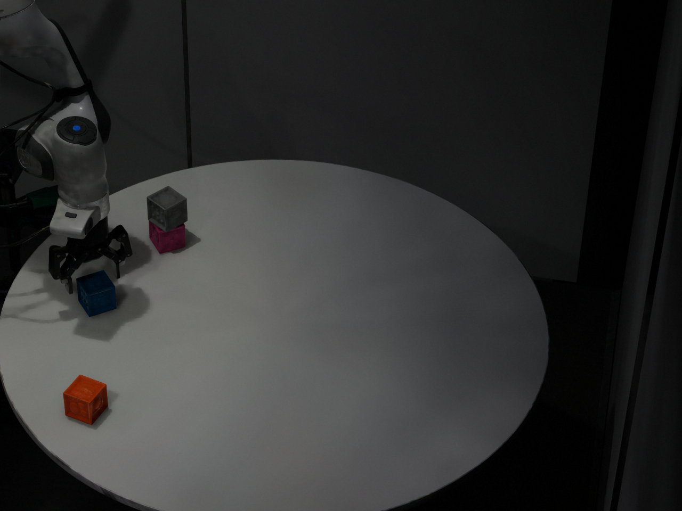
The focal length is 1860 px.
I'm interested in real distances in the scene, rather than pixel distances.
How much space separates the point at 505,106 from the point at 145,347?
1349 millimetres

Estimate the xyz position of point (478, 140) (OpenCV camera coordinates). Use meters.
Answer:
(0.325, -0.272, 4.400)

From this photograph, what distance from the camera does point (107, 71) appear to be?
4.477 metres

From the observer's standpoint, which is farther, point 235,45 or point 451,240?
point 235,45

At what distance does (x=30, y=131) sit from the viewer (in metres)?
3.206

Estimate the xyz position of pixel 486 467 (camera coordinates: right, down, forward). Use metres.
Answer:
(0.323, 0.473, 4.133)

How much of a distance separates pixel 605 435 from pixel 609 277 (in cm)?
54.3

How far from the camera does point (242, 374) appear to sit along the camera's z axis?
3.266 meters

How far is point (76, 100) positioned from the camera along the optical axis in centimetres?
326.1

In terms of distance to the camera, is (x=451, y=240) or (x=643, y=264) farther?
(x=451, y=240)

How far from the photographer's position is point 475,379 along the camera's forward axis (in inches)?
128.74

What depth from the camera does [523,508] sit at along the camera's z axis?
4043 millimetres

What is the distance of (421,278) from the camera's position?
3481mm

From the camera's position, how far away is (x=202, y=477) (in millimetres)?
3069

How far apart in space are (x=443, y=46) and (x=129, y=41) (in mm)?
753

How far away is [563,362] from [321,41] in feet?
3.120
